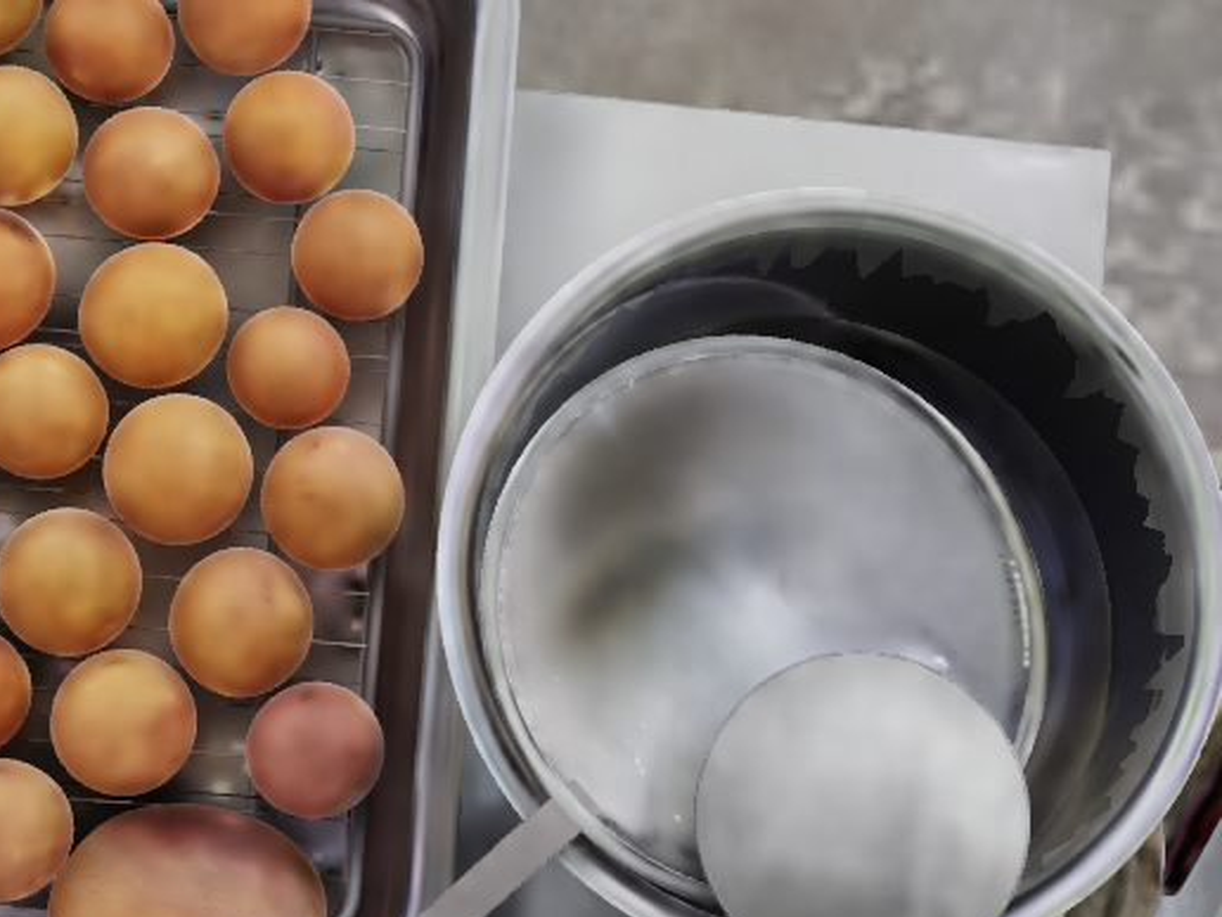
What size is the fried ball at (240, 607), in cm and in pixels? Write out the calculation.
Physical size: about 4.0 cm
Edges: (240, 547), (240, 696)
Apparent size = 696 - 547 = 149 px
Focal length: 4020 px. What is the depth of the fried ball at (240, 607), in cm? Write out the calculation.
Distance = focal length * physical size / apparent size = 4020 * 4.0 / 149 = 107.9 cm
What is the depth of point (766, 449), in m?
1.08
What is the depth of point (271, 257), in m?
1.14
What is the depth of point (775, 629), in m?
1.07
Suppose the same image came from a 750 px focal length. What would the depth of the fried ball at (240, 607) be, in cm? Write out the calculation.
Distance = focal length * physical size / apparent size = 750 * 4.0 / 149 = 20.1 cm
